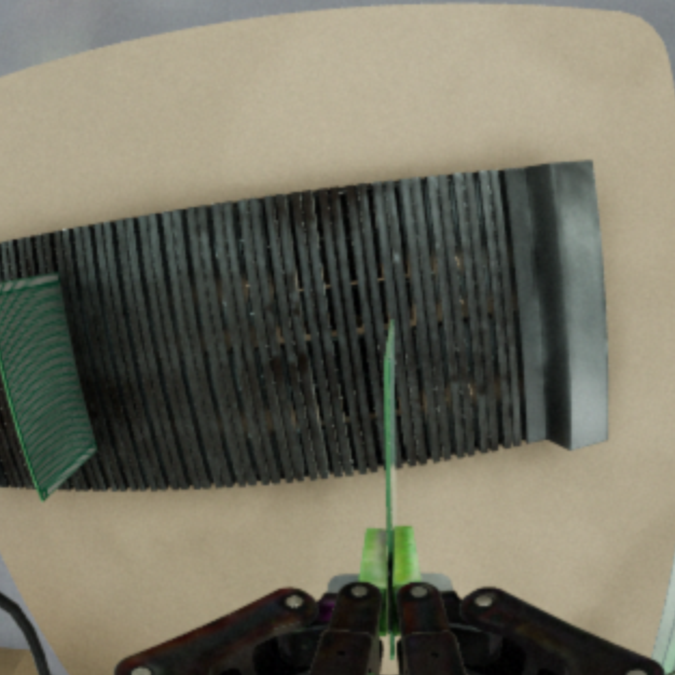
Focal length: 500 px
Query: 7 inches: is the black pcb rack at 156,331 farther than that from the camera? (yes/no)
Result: Yes.
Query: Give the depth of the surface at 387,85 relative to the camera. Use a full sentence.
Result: The range from the camera to the surface at 387,85 is 11.2 inches.
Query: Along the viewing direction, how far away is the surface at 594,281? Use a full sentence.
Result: From where the picture was taken, the surface at 594,281 is about 10.2 inches away.
